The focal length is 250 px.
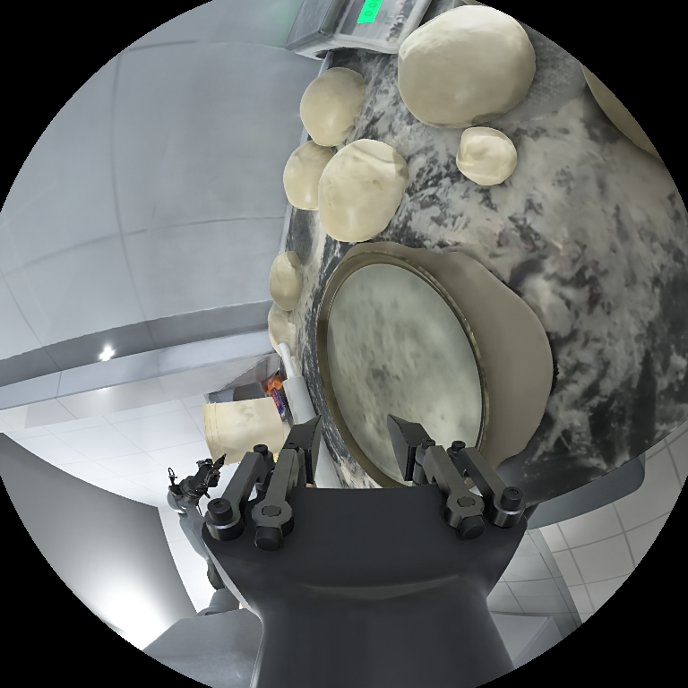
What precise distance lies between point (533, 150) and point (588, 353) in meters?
0.182

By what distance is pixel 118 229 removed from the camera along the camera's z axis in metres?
0.436

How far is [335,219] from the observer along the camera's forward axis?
33.2 centimetres

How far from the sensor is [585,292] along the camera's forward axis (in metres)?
0.135

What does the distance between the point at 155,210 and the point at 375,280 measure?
23.72 inches

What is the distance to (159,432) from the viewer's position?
3.960 ft

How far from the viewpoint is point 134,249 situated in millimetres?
505

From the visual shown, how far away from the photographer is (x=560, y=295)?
15.6 centimetres

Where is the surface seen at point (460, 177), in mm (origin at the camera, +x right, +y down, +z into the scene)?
(125, -177, 210)

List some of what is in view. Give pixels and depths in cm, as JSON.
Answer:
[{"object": "rolling pin", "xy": [300, 391], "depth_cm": 71.7}, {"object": "small pale dough ball", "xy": [493, 148], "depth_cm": 14.5}]

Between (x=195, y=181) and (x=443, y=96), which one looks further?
(x=195, y=181)

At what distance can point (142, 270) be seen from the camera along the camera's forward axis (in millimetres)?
565

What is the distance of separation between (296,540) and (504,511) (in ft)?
0.179

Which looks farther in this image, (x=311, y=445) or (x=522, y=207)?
(x=522, y=207)

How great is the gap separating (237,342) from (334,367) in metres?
0.558

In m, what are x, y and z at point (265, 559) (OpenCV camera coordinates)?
(-0.018, 0.050, 0.042)

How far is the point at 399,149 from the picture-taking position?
0.268 m

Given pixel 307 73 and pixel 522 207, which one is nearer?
pixel 522 207
